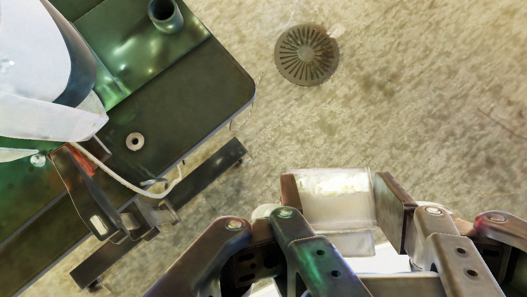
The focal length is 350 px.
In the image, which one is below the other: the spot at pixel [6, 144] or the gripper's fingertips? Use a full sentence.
The gripper's fingertips appear below the spot at pixel [6, 144] in the image.
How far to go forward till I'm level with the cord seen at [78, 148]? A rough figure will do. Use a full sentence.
Ignoring sideways offset, the cord seen at [78, 148] is ahead of the fingertips along the gripper's pointing direction by 0.17 m.
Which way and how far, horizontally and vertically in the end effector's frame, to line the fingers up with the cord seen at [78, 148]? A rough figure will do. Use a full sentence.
The gripper should go 0.21 m to the left and 0.03 m down.
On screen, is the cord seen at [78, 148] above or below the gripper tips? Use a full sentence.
The cord seen at [78, 148] appears above the gripper tips in the photo.
